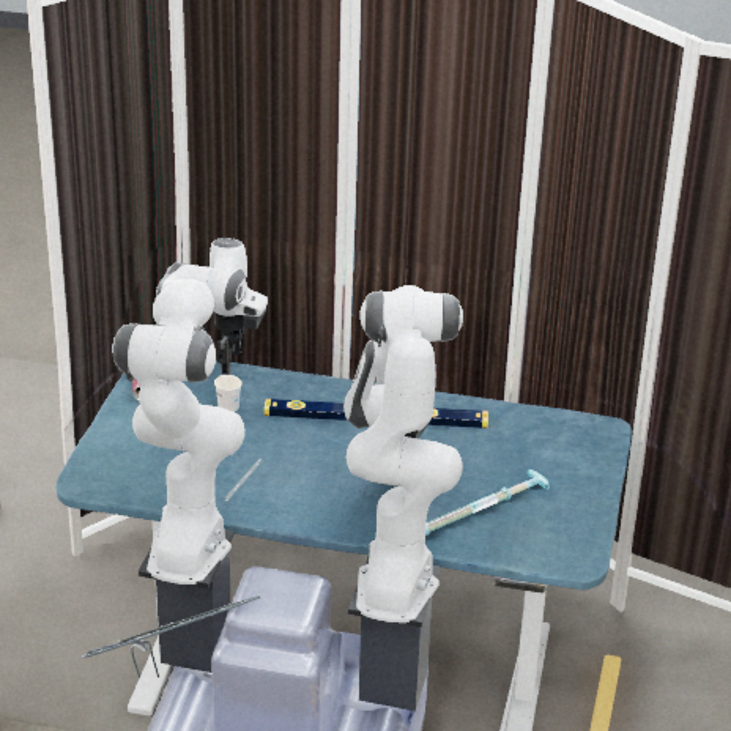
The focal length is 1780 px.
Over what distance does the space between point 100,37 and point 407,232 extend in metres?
1.003

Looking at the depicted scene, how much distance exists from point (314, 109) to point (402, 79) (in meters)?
0.249

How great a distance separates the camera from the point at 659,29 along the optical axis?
4289 millimetres

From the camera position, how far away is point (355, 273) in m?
4.993

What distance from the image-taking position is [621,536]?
503.4 cm

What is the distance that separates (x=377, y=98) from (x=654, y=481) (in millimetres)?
1286

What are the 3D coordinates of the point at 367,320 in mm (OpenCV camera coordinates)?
(5, -96, 3802)

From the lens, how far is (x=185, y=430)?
12.605 ft

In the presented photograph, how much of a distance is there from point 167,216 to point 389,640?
1.476 m

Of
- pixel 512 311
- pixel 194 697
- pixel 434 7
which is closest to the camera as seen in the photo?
pixel 194 697

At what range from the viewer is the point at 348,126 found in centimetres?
473.9

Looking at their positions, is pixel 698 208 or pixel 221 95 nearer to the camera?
pixel 698 208

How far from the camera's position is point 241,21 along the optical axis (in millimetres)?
4635

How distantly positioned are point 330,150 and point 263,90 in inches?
9.41

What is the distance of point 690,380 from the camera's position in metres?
4.685

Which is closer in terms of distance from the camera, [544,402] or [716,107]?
[716,107]

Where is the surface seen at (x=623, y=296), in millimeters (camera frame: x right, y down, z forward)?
(679, -180, 4715)

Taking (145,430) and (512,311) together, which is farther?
(512,311)

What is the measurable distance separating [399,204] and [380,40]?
1.578 ft

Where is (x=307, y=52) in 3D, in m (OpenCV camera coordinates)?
(-0.150, -0.816, 4.651)

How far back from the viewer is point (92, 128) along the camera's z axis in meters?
4.644

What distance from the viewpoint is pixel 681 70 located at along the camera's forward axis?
4274mm

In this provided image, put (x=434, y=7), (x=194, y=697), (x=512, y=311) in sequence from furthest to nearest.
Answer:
(x=512, y=311)
(x=434, y=7)
(x=194, y=697)
